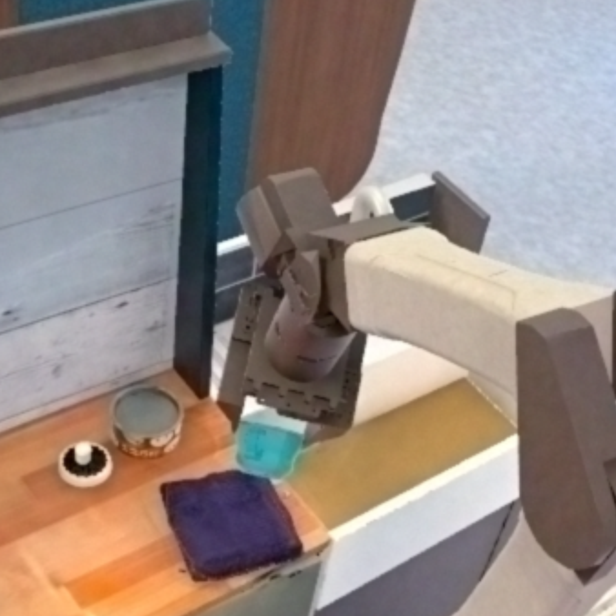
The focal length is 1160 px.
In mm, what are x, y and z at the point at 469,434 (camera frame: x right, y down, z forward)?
(177, 139, 1260)

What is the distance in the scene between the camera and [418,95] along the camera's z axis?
2.594m

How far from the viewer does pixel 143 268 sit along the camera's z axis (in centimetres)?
103.2

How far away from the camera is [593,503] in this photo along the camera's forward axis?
53.1 centimetres

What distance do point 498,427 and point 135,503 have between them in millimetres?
447

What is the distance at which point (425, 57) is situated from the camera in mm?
2719

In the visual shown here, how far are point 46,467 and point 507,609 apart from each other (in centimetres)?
51.1

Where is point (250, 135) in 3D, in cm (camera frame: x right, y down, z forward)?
(-9.3, -28.2, 197.0)

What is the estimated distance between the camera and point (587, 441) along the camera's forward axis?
1.749 ft

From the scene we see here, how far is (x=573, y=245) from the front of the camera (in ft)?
7.463

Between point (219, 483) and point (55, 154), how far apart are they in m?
0.318

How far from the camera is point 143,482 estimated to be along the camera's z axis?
103.4 cm

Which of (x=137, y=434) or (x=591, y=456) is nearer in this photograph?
(x=591, y=456)

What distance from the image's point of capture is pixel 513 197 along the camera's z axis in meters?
2.363

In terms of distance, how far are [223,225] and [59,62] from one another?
1225 millimetres
